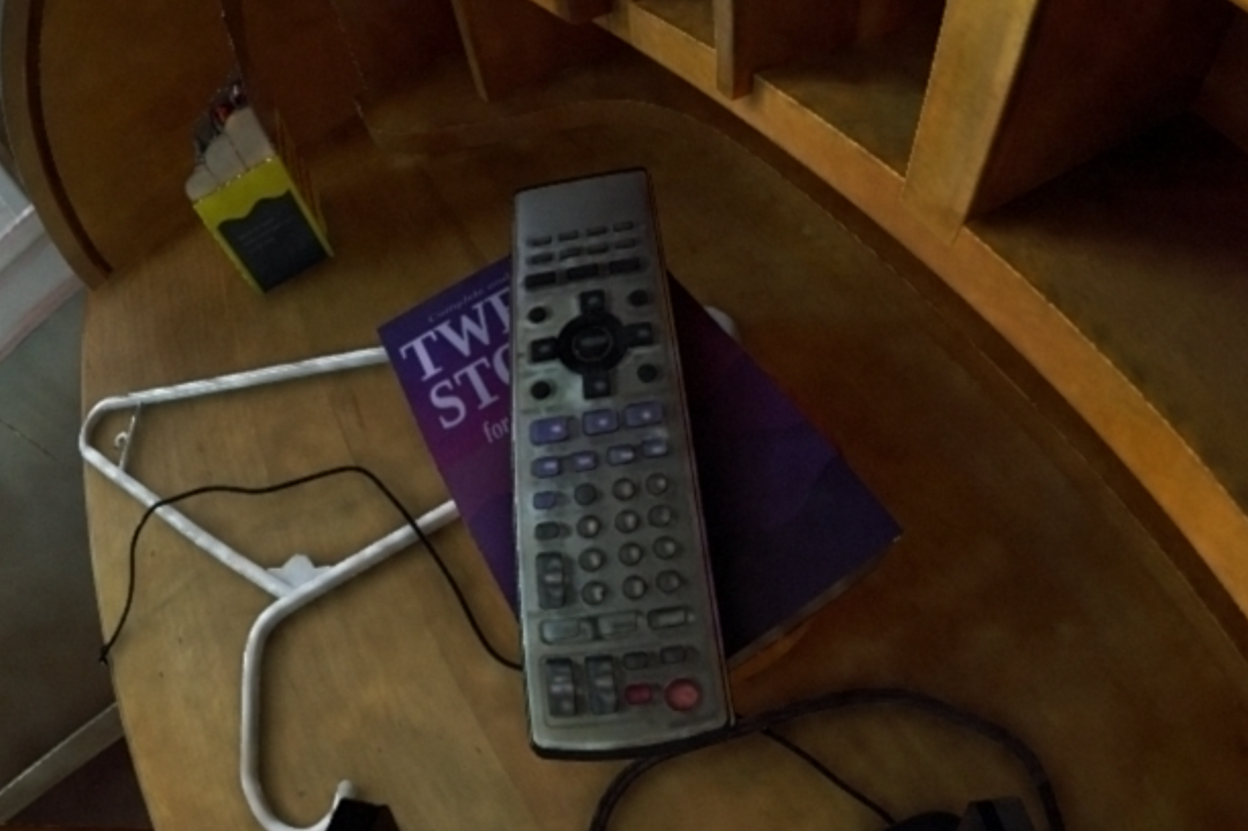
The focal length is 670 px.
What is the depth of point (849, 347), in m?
0.311
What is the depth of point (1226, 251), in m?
0.128
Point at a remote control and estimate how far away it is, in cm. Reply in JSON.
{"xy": [589, 237], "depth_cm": 21.3}
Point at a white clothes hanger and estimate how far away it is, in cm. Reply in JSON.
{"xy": [298, 571], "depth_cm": 26.4}
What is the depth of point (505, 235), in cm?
35.6
